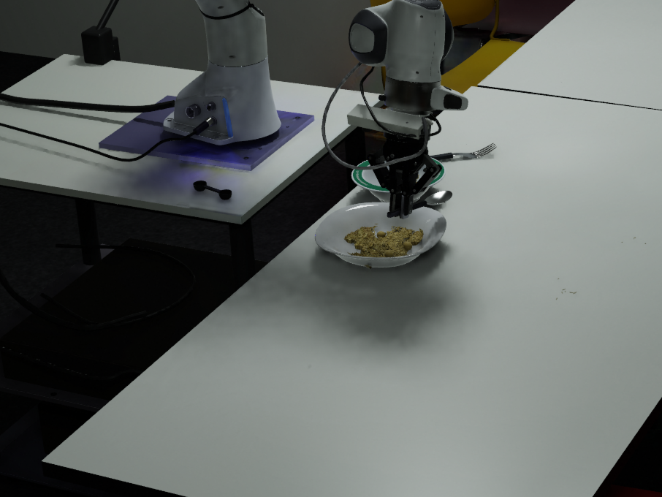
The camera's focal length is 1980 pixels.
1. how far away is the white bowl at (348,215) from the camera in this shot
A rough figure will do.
3.4 meters
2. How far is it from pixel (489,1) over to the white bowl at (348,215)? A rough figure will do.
1.7 meters
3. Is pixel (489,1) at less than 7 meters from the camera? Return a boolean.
True
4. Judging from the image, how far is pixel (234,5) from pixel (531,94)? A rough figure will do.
0.7 meters
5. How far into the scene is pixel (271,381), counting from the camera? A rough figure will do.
3.0 meters
